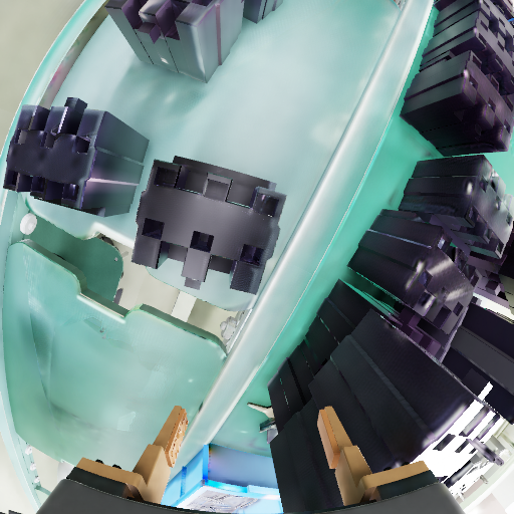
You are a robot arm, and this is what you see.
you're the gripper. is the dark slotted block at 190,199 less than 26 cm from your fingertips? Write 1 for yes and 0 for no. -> 1
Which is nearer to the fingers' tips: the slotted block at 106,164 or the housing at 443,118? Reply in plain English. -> Among the slotted block at 106,164 and the housing at 443,118, the end effector's fingertips are closer to the slotted block.
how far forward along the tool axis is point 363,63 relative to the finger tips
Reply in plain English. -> The approach depth from the fingertips to point 363,63 is about 20.2 cm.
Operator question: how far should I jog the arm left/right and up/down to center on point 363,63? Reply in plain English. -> Centering the claw on point 363,63 means moving it 15.6 cm to the right and 34.5 cm up.
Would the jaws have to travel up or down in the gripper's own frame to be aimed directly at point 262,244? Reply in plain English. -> For pointing at point 262,244, the required vertical shift in the gripper's own frame is up.
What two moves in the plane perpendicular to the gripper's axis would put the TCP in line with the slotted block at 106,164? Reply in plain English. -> The alignment correction needed for the slotted block at 106,164 in the end effector's frame is 12.9 cm to the left and 16.0 cm up.
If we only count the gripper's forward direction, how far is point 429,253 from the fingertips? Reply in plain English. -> Along the tool axis, point 429,253 sits beyond the tool tip by 9.6 cm.
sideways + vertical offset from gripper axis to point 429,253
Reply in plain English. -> The sideways and vertical offset from the gripper's axis to point 429,253 is 16.4 cm to the right and 8.1 cm up.
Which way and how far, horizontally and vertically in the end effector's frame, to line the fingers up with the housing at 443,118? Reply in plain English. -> The alignment correction needed for the housing at 443,118 in the gripper's own frame is 23.9 cm to the right and 24.8 cm up.
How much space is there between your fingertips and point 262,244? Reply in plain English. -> The distance separating point 262,244 from the fingertips is 12.3 cm.
